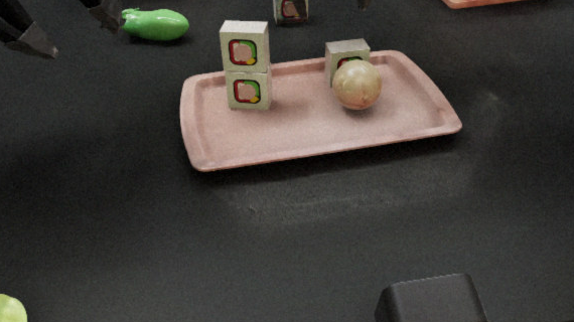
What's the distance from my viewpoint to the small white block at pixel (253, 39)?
Roughly 42.2 cm.
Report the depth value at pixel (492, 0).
Roughly 61.9 cm.
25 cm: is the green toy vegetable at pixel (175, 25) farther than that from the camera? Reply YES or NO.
YES.
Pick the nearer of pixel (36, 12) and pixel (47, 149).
Pixel (47, 149).
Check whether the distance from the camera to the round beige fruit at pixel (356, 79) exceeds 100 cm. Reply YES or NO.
NO.
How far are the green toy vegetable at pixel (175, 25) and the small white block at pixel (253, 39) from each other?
Roughly 17.0 cm.
